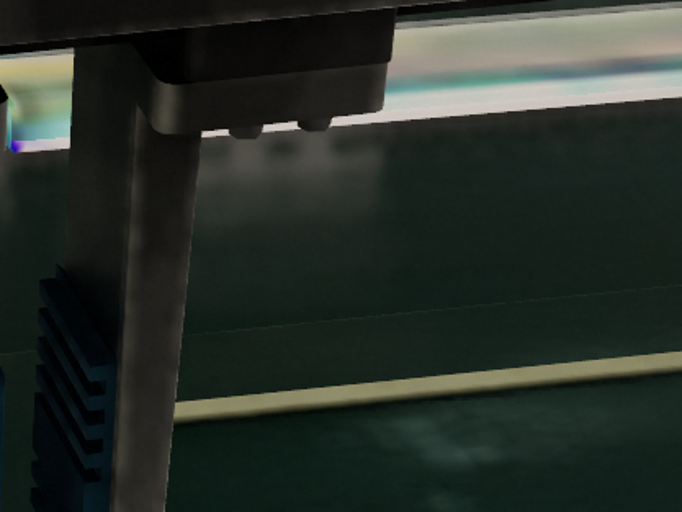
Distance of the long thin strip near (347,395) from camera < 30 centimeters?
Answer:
no
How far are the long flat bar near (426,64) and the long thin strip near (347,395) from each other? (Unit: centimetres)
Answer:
around 16.1 centimeters
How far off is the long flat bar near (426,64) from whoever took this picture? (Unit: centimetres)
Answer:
around 74.1 centimeters
